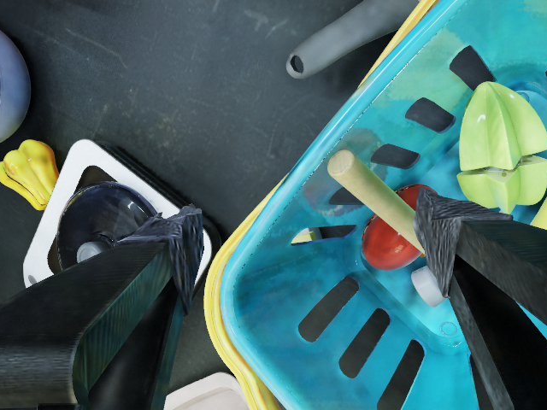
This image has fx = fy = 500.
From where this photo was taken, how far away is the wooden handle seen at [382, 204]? roughly 250 mm
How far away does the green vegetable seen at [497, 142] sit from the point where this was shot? roughly 281 mm
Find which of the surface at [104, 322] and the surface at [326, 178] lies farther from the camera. the surface at [326, 178]
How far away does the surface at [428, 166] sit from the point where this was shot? roughly 338 mm
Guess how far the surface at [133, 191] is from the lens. roughly 391 mm
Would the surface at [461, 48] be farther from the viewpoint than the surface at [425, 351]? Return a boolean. false
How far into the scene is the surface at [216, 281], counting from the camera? roughly 272 mm
